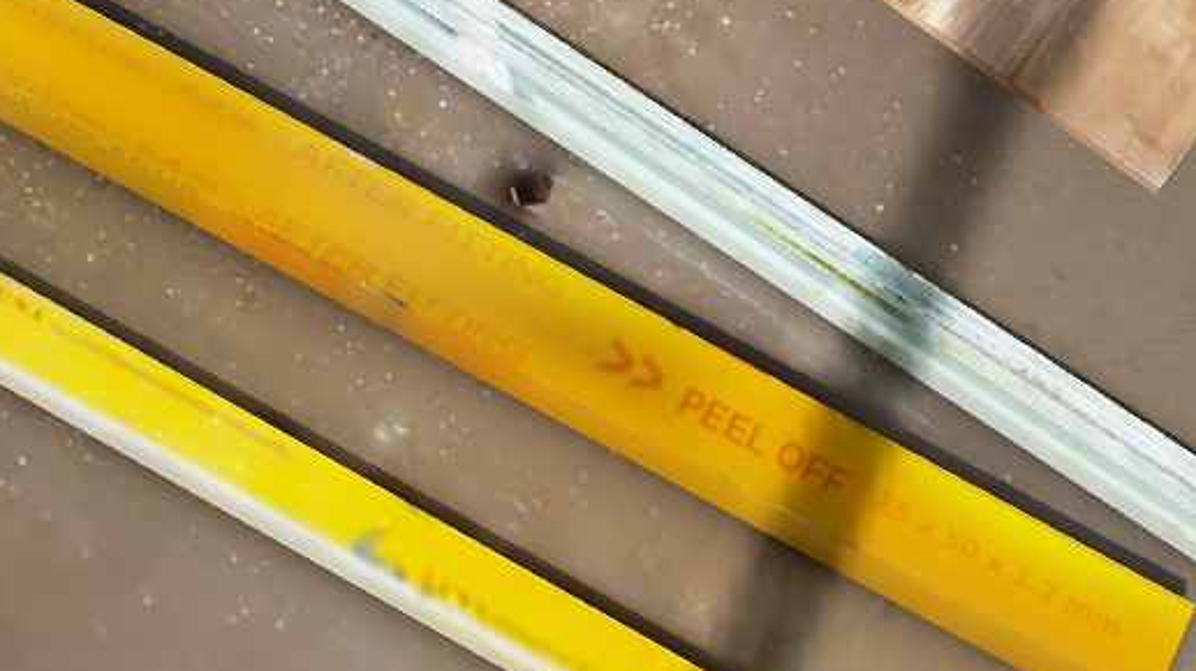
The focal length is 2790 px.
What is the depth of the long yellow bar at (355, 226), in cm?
110.4
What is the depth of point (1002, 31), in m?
1.117
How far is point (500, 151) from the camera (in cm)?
114.8
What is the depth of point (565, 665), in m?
1.050
